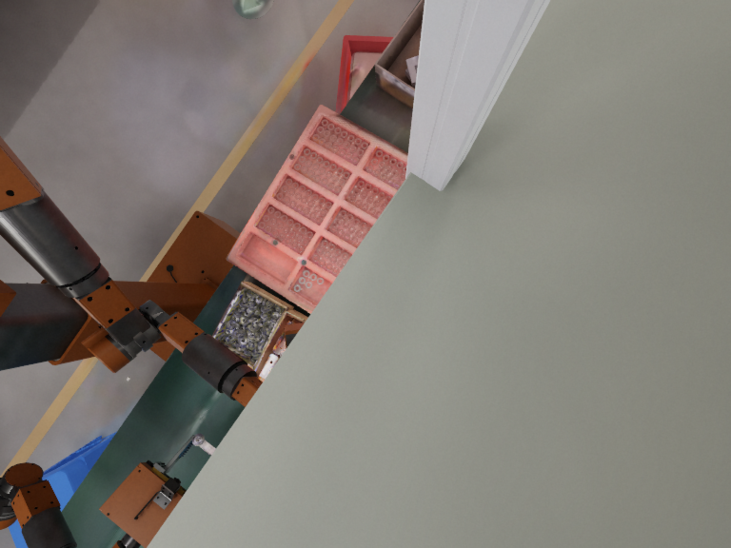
What is the depth value of the spot at pixel x=365, y=88? Answer in a sentence.
The depth is 85.6 centimeters.

Quick one: the washers located at x=291, y=199 nearer the lens than the spot at pixel x=592, y=482?
No.

camera to the spot at pixel x=634, y=225 distance pls
Answer in a sentence.
It's about 33.9 centimeters away.

Compared with the spot at pixel x=380, y=19, is the spot at pixel x=69, y=484 closer to the camera?
Yes.

Depth to the spot at pixel x=480, y=337, please. Tell me briefly.
34.5 centimeters from the camera.

